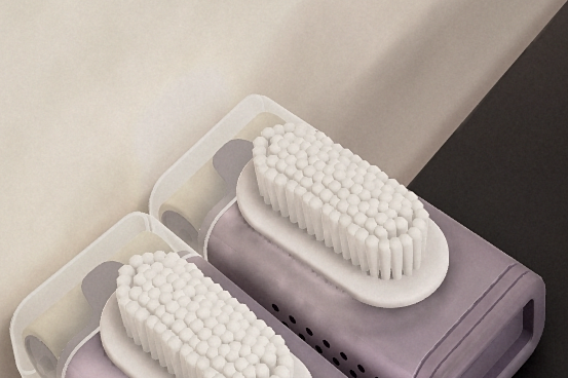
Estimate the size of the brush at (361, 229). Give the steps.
True span ≈ 8.6 cm
Opposite edges: (252, 154), (440, 284)
Span in pixels = √((440 - 252)² + (284 - 154)²) = 229 px
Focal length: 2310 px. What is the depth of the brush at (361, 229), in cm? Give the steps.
Distance from the camera = focal length · true span / span in pixels = 2310 · 8.6 / 229 = 86.8 cm
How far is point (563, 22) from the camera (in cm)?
99.9
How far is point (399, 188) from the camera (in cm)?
85.3
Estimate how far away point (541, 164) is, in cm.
94.9
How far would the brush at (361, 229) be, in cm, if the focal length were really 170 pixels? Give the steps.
Distance from the camera = focal length · true span / span in pixels = 170 · 8.6 / 229 = 6.4 cm
